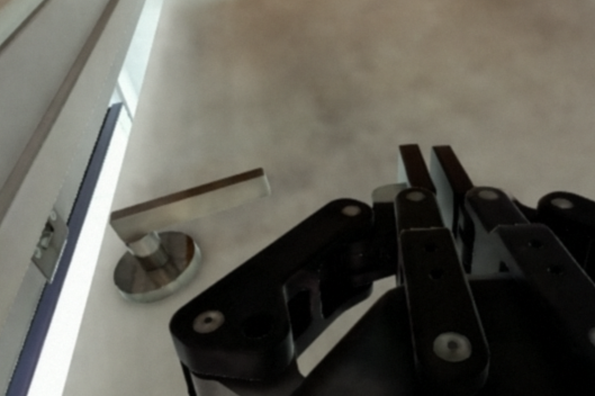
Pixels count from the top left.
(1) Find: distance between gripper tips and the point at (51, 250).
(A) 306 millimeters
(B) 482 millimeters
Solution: A
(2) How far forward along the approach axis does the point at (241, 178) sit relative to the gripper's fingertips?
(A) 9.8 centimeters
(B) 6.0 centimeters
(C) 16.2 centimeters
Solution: C
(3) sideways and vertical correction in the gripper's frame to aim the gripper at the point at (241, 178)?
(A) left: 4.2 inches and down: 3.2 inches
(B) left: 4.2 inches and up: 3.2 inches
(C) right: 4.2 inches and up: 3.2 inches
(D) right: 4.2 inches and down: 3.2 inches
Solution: A
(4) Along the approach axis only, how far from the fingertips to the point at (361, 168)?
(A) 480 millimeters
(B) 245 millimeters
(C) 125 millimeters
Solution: B
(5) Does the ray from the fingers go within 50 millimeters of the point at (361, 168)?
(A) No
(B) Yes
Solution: A
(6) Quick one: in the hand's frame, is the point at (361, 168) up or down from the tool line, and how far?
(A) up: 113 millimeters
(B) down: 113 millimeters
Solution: B
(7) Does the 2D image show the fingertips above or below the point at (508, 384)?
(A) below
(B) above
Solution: B
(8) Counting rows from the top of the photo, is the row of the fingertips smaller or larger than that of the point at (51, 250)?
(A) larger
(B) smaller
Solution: B
